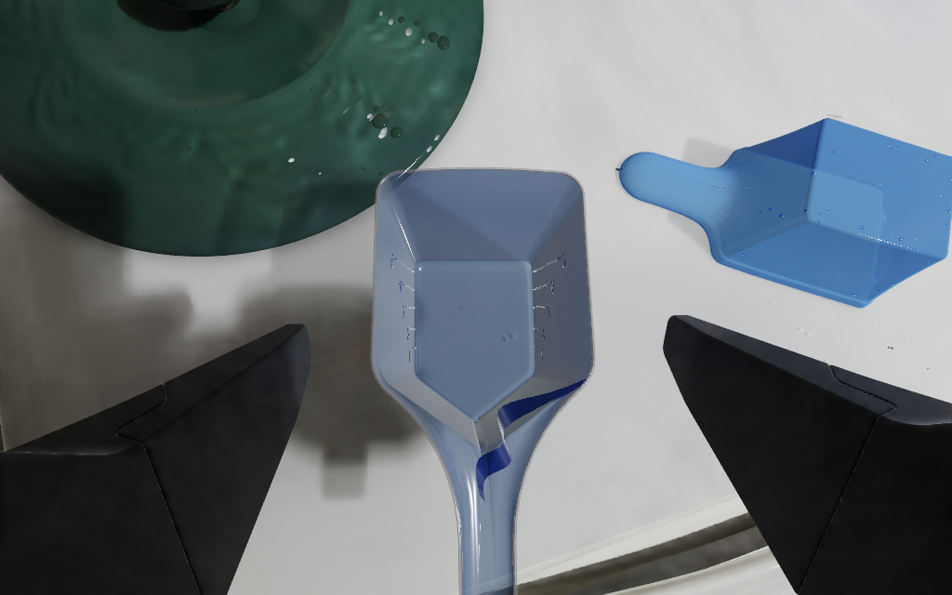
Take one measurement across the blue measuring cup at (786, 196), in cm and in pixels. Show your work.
True span ≈ 6.5 cm
Edge pixels: (761, 277), (809, 124)
Span in the image = √((809 − 761)² + (277 − 124)²) = 160 px
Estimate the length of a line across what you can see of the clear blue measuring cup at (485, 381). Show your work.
True span ≈ 6.2 cm
Edge pixels: (376, 381), (589, 381)
Span in the image = 589 − 376 = 213 px
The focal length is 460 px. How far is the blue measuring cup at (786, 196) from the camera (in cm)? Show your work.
Distance from the camera = focal length × true span / span in the image = 460 × 6.5 / 160 = 18.7 cm
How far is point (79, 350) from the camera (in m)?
0.192
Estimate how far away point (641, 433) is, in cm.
19.8
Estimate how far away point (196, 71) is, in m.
0.210
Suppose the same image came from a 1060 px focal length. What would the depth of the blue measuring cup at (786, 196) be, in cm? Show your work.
Distance from the camera = focal length × true span / span in the image = 1060 × 6.5 / 160 = 43.1 cm
